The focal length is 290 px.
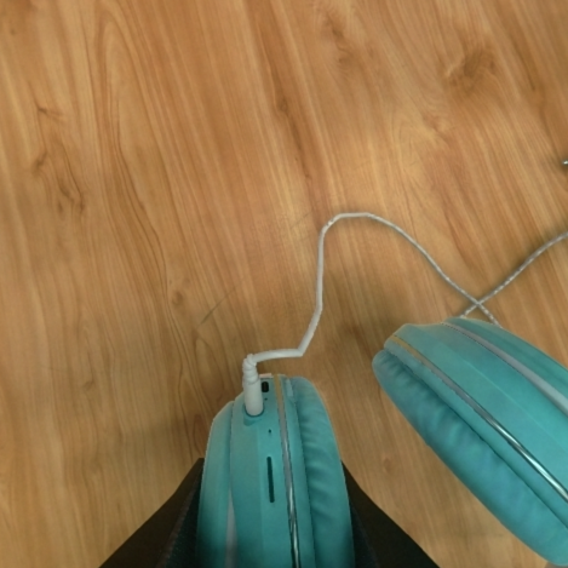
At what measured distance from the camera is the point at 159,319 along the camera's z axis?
199 millimetres

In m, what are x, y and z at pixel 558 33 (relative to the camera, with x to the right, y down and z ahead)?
(0.208, -0.194, 0.211)

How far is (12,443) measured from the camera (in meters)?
0.196

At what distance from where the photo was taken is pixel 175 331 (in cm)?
20.1

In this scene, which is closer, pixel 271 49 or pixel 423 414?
pixel 423 414

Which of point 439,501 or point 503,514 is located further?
point 439,501

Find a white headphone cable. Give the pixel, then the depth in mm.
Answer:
[251, 378], 105 mm

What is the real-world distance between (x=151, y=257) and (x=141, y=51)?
0.511 feet

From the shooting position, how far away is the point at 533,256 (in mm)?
214

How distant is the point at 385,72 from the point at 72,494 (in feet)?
1.223

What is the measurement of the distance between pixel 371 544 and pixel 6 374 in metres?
0.239

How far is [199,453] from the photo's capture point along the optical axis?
20.8cm

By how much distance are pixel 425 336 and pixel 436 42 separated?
8.91 inches

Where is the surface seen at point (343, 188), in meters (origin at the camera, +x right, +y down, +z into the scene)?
(0.042, -0.073, 0.205)

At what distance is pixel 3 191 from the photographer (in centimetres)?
18.3

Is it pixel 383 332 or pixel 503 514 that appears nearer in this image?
pixel 503 514

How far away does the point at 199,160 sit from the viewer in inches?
7.65

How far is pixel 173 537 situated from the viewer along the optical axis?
0.092m
